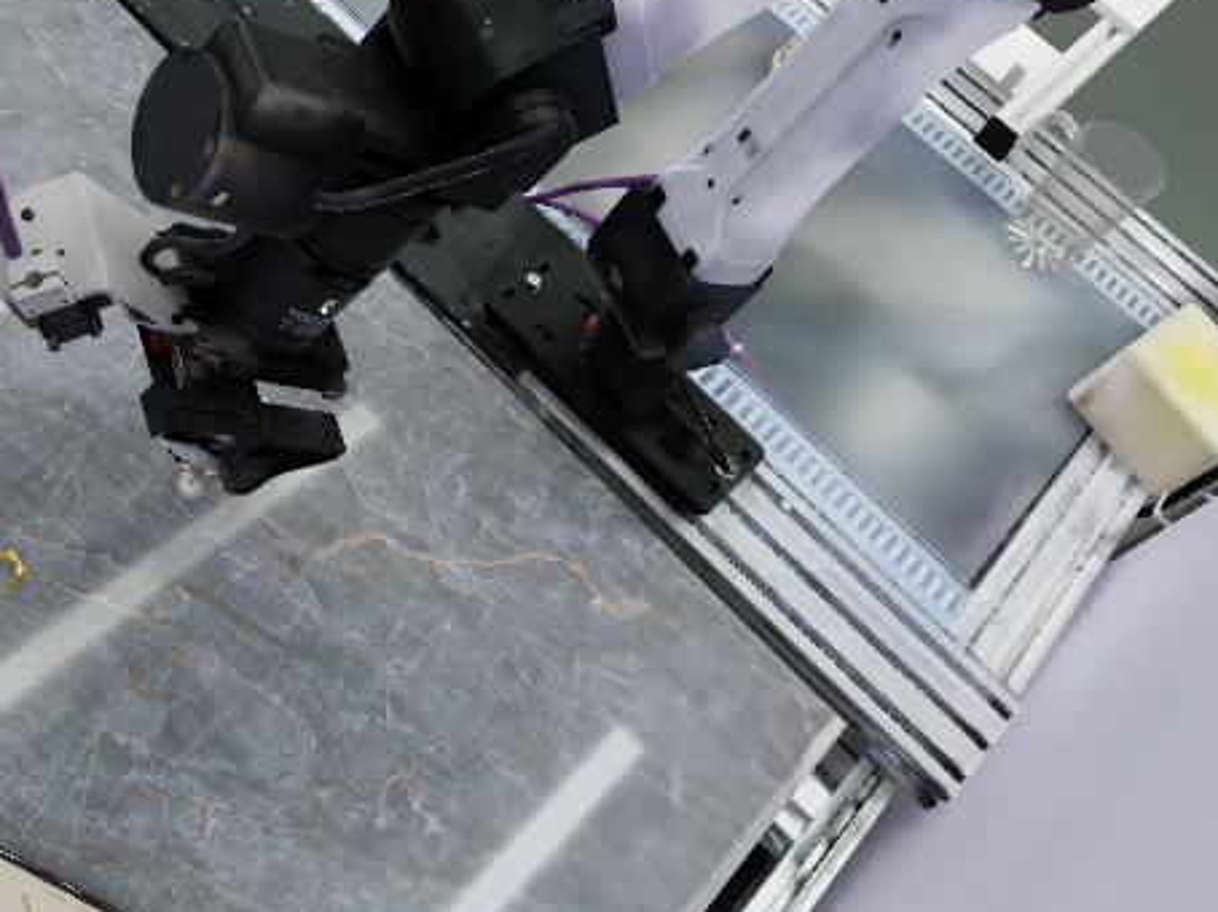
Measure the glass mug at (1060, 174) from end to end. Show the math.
Actual size ≈ 10.6 cm
Edges: (1024, 129), (1107, 232)
Size in pixels = sqrt((1107 - 1024)^2 + (232 - 129)^2) = 132 px
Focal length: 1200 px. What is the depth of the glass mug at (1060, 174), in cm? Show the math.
Distance = focal length * actual size / size in pixels = 1200 * 10.6 / 132 = 96.4 cm
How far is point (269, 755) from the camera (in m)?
0.608
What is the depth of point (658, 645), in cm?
70.3
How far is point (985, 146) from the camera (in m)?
1.023
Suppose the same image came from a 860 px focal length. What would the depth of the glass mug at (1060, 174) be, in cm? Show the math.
Distance = focal length * actual size / size in pixels = 860 * 10.6 / 132 = 69.1 cm
